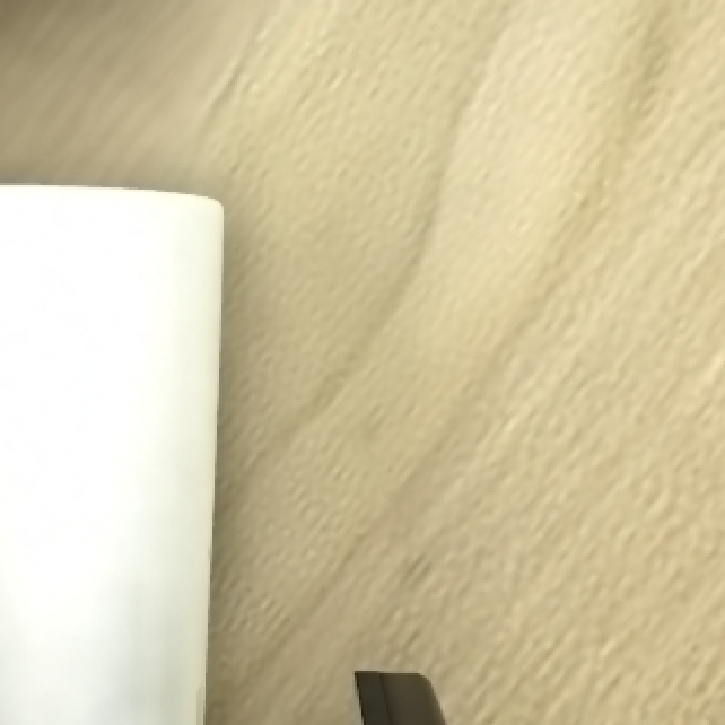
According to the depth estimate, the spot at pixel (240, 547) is 0.128 metres from the camera.
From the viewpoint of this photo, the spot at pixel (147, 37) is 0.123 metres away.
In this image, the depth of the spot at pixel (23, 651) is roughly 0.097 metres.
